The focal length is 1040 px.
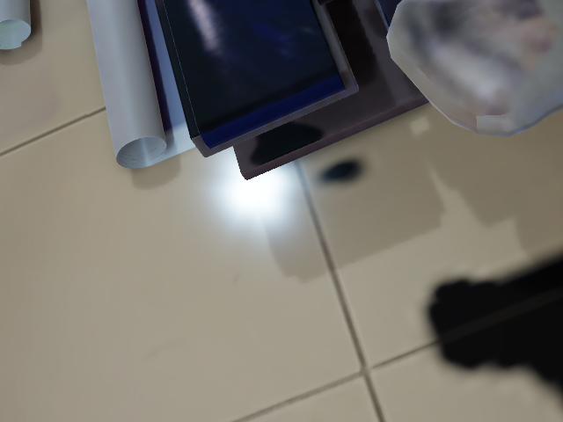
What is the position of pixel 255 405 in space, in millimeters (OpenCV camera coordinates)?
(-23, 169, 903)

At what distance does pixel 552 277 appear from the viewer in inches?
34.27

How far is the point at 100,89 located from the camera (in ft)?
3.805

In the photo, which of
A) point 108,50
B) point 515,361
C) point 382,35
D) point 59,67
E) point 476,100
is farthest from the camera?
point 59,67

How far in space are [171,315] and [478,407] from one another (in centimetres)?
30.4

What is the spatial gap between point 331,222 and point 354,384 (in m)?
0.163

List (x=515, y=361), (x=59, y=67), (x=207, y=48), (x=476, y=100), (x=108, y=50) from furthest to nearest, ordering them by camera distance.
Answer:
(x=59, y=67)
(x=108, y=50)
(x=207, y=48)
(x=515, y=361)
(x=476, y=100)

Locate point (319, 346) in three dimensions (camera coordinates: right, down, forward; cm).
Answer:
(3.3, 11.9, 91.1)

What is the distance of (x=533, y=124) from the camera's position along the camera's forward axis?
2.547 ft

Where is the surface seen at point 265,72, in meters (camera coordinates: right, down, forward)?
(-0.014, -0.121, 0.912)

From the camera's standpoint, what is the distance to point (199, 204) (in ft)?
3.390

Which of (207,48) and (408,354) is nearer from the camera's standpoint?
(408,354)

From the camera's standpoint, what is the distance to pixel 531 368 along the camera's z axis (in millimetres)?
838

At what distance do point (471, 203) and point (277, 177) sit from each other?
196mm

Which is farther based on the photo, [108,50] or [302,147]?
[108,50]

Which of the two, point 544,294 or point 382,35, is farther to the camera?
point 382,35

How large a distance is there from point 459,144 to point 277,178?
0.179 meters

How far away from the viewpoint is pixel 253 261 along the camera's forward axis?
38.51 inches

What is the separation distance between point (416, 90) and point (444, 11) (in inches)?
7.37

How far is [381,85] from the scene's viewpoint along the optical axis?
101.0 cm

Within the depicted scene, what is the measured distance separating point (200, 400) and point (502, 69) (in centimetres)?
39.2

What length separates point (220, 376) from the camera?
929 mm

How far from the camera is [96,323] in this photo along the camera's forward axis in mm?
1003
